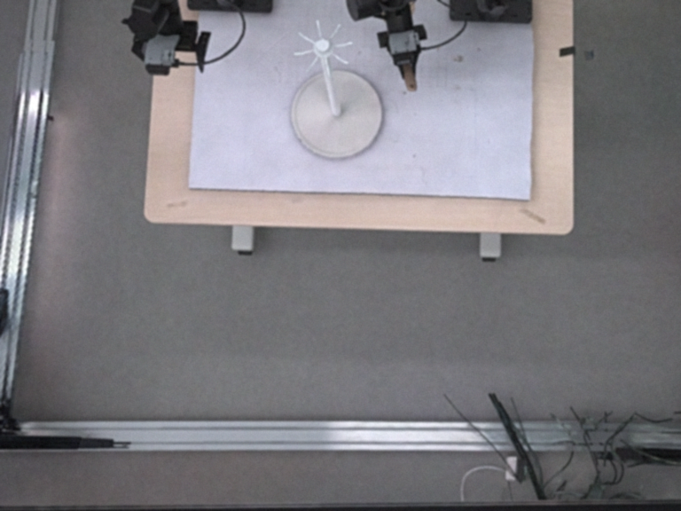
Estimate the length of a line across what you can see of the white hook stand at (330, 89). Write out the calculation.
Physical size ≈ 17.3 cm
Edge pixels: (299, 89), (373, 89)
Size in the image = 373 − 299 = 74 px
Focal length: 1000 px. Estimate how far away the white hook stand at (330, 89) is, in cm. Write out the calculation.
Depth = focal length × physical size / size in the image = 1000 × 17.3 / 74 = 233.8 cm
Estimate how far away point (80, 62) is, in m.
2.99
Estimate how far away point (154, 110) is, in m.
2.35
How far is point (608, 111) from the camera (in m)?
3.06
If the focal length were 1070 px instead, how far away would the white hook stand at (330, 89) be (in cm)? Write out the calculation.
Depth = focal length × physical size / size in the image = 1070 × 17.3 / 74 = 250.1 cm
